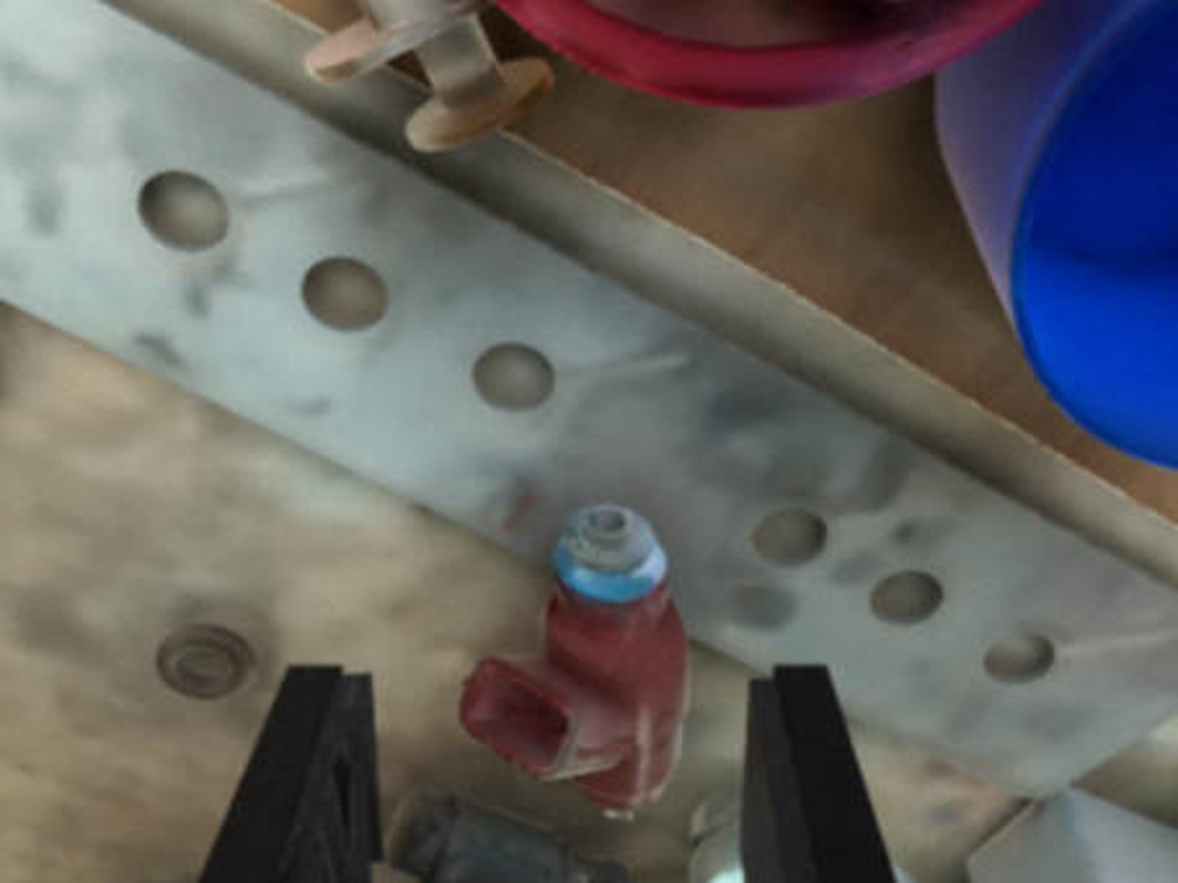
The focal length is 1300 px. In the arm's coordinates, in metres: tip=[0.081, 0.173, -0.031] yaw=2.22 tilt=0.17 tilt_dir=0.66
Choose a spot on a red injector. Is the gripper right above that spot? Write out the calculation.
Red injector: at (621, 739)
Spot straight below the gripper: (560, 728)
Offset right in the image ≈ 0.008 m
Offset up in the image ≈ -0.002 m
Image right, in the arm's axes = (cos(yaw), sin(yaw)) = (cos(2.22), sin(2.22)) = (-0.605, 0.797)
Image up, in the arm's axes = (-sin(yaw), cos(yaw)) = (-0.797, -0.605)
Move = offset right · image right + offset up · image up = 0.008 · (-0.605, 0.797) + (-0.002) · (-0.797, -0.605) = (-0.003, 0.008) m
Target = tip + move = (0.081, 0.173) + (-0.003, 0.008) = (0.078, 0.181) m
Length of the move = √((-0.003)² + 0.008²) = 0.009 m
Lined up (within 0.02 m)? 0.009 < 0.02, so yes
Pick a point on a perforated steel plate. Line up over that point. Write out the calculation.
Perforated steel plate: at (383, 391)
Spot straight below the gripper: (560, 728)
Offset right in the image ≈ -0.022 m
Offset up in the image ≈ 0.037 m
Image right, in the arm's axes = (cos(yaw), sin(yaw)) = (cos(2.22), sin(2.22)) = (-0.605, 0.797)
Image up, in the arm's axes = (-sin(yaw), cos(yaw)) = (-0.797, -0.605)
Move = offset right · image right + offset up · image up = -0.022 · (-0.605, 0.797) + 0.037 · (-0.797, -0.605) = (-0.016, -0.040) m
Target = tip + move = (0.081, 0.173) + (-0.016, -0.040) = (0.065, 0.133) m
Length of the move = √((-0.016)² + (-0.040)²) = 0.043 m
Lined up already (within 0.02 m)? 0.043 ≥ 0.02, so no
